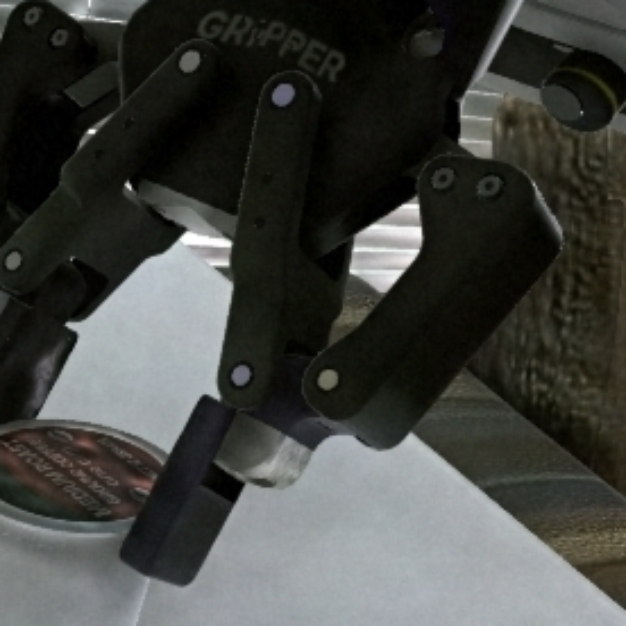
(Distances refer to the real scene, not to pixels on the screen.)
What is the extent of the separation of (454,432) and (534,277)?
333mm

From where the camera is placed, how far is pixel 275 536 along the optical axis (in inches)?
14.98

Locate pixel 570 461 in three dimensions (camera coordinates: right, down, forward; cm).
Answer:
(11.1, 6.4, 60.4)

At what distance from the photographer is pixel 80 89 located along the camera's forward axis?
32.8 centimetres

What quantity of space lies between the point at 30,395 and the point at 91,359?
153 millimetres

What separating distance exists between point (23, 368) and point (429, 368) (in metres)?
0.093

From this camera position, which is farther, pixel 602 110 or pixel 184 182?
pixel 602 110

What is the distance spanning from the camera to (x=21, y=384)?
0.309m

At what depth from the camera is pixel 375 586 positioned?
36.7cm

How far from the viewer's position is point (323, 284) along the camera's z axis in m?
0.292

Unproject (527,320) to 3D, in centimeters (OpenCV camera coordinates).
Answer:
(10.2, 0.4, 67.4)

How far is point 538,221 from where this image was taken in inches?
10.54

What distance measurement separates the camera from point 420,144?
28.0cm

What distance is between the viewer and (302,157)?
280 mm

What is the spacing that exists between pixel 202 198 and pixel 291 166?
0.95 inches
